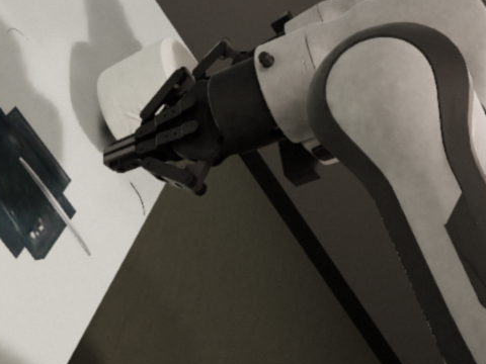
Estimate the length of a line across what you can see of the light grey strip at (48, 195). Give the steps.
Real size ≈ 13.0 cm
Edge pixels: (20, 156), (89, 251)
Apparent size = sqrt((89 - 20)^2 + (251 - 156)^2) = 117 px
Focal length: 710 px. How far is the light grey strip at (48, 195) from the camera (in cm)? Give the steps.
Distance from the camera = focal length * real size / apparent size = 710 * 13.0 / 117 = 78.9 cm
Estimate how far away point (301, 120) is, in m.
0.560
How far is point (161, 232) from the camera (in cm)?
245.5
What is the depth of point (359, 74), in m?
0.424
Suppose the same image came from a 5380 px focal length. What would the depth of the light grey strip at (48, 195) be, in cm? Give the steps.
Distance from the camera = focal length * real size / apparent size = 5380 * 13.0 / 117 = 597.8 cm
